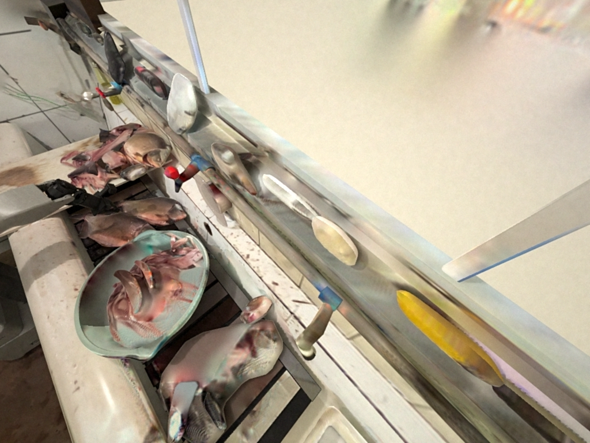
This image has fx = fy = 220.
Query: What's the camera's distance to the spot at pixel column 162, row 409?
Result: 713 millimetres
Query: What's the camera's distance to the spot at pixel column 191, row 394?
Result: 690 millimetres
Query: What's the camera's distance to the whole fish seen at column 162, row 214?
Result: 1115 millimetres
Query: What's the camera's distance to the spot at pixel column 154, row 239?
Result: 929 millimetres
